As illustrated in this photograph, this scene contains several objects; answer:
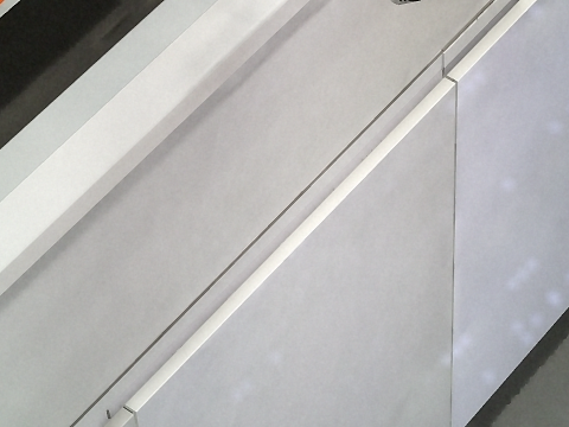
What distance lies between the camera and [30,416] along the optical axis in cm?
156.9

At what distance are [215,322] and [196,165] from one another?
15.8 cm

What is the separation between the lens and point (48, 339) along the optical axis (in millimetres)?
1539

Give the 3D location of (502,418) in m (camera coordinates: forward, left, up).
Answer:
(2.368, -0.213, -0.200)

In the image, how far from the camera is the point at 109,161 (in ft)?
4.863

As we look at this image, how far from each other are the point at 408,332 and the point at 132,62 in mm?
560

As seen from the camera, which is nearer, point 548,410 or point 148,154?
point 148,154

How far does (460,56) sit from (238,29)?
344 mm

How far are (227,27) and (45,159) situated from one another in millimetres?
155

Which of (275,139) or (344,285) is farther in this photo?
(344,285)

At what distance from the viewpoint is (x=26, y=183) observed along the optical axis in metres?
1.459

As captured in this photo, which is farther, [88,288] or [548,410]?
[548,410]

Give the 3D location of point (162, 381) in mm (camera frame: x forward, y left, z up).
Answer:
(1673, 84, -116)

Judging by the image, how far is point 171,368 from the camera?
1.680m

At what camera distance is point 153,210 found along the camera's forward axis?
61.81 inches

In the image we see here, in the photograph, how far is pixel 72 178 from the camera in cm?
147.0

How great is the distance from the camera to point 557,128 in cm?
205.7
